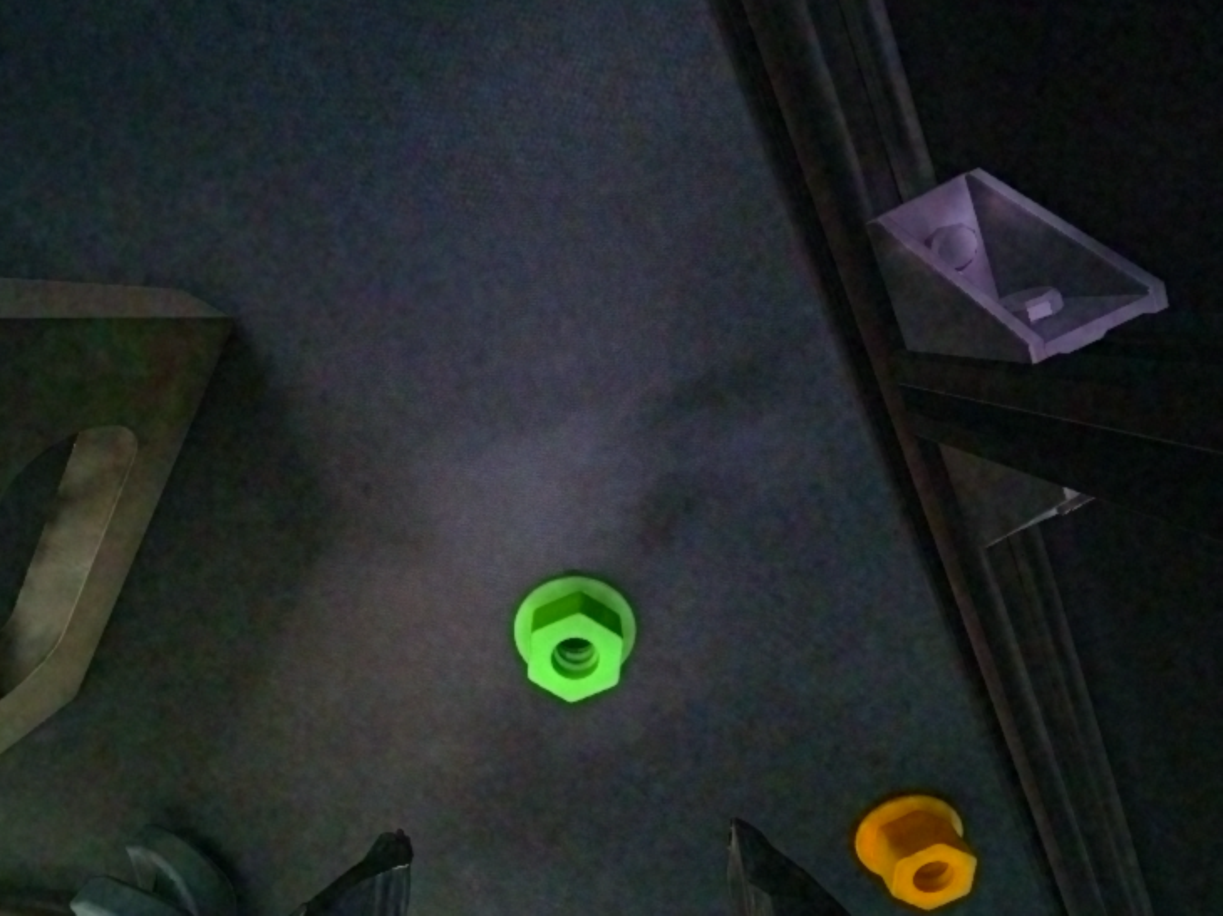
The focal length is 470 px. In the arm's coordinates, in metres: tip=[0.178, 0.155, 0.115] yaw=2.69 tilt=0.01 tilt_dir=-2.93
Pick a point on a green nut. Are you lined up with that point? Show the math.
Green nut: pixel (603, 605)
Going straight down, the gripper lands at: (573, 623)
Error right in the image ≈ 0.008 m
Error up in the image ≈ 0.008 m
Image right, in the arm's axes = (cos(yaw), sin(yaw)) = (cos(2.69), sin(2.69)) = (-0.900, 0.436)
Image up, in the arm's axes = (-sin(yaw), cos(yaw)) = (-0.436, -0.900)
Move = error right · image right + error up · image up = 0.008 · (-0.900, 0.436) + 0.008 · (-0.436, -0.900) = (-0.011, -0.004) m
Goal = tip + move = (0.178, 0.155) + (-0.011, -0.004) = (0.167, 0.151) m
Distance to move = √((-0.011)² + (-0.004)²) = 0.012 m
Lined up (within 0.02 m)? 0.012 < 0.02, so yes
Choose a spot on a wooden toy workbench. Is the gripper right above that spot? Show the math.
Wooden toy workbench: pixel (144, 379)
Going straight down, the gripper lands at: (573, 623)
Error right in the image ≈ -0.089 m
Error up in the image ≈ 0.073 m
Image right, in the arm's axes = (cos(yaw), sin(yaw)) = (cos(2.69), sin(2.69)) = (-0.900, 0.436)
Image up, in the arm's axes = (-sin(yaw), cos(yaw)) = (-0.436, -0.900)
Move = error right · image right + error up · image up = -0.089 · (-0.900, 0.436) + 0.073 · (-0.436, -0.900) = (0.048, -0.105) m
Goal = tip + move = (0.178, 0.155) + (0.048, -0.105) = (0.226, 0.050) m
Distance to move = √(0.048² + (-0.105)²) = 0.115 m
Lined up (within 0.02 m)? 0.115 ≥ 0.02, so no
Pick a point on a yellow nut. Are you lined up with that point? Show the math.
Yellow nut: pixel (917, 828)
Going straight down, the gripper lands at: (573, 623)
Error right in the image ≈ 0.106 m
Error up in the image ≈ -0.067 m
Image right, in the arm's axes = (cos(yaw), sin(yaw)) = (cos(2.69), sin(2.69)) = (-0.900, 0.436)
Image up, in the arm's axes = (-sin(yaw), cos(yaw)) = (-0.436, -0.900)
Move = error right · image right + error up · image up = 0.106 · (-0.900, 0.436) + (-0.067) · (-0.436, -0.900) = (-0.066, 0.107) m
Goal = tip + move = (0.178, 0.155) + (-0.066, 0.107) = (0.112, 0.262) m
Distance to move = √((-0.066)² + 0.107²) = 0.126 m
Lined up (within 0.02 m)? 0.126 ≥ 0.02, so no
